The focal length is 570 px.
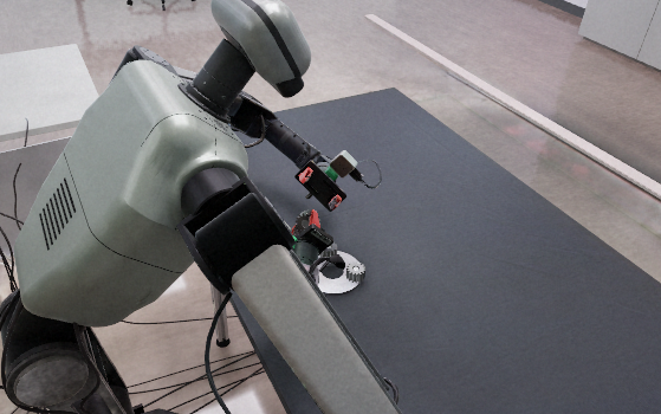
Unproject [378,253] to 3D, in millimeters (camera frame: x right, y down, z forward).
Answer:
(114, 110, 1345)

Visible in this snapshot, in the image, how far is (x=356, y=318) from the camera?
1184mm

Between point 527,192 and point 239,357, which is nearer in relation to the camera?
point 527,192

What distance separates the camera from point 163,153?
28.27 inches

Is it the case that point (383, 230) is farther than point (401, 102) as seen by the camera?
No

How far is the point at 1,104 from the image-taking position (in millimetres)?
2113

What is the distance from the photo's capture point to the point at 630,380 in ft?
3.60

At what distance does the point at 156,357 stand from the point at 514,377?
4.893 feet

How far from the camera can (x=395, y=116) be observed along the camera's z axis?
1.88m

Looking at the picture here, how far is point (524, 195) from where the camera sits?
155.5 cm

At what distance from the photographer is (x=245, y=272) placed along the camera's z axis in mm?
652

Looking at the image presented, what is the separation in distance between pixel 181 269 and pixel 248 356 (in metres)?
1.45

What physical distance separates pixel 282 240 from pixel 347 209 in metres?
0.82

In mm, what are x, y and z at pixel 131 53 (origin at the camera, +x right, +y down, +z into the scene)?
(-352, -271, 987)

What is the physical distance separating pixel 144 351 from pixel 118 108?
158.9 centimetres

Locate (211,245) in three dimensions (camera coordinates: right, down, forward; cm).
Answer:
(-13.7, 4.4, 64.7)

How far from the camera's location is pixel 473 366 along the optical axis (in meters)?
1.10

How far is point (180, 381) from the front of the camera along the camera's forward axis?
2078 millimetres

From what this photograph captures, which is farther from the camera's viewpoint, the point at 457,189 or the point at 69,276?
the point at 457,189

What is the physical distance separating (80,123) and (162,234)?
278 mm

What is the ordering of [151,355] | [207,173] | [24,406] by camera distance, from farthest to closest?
1. [151,355]
2. [24,406]
3. [207,173]

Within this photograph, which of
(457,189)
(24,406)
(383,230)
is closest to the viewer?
(24,406)

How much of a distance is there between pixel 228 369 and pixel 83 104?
1151 mm
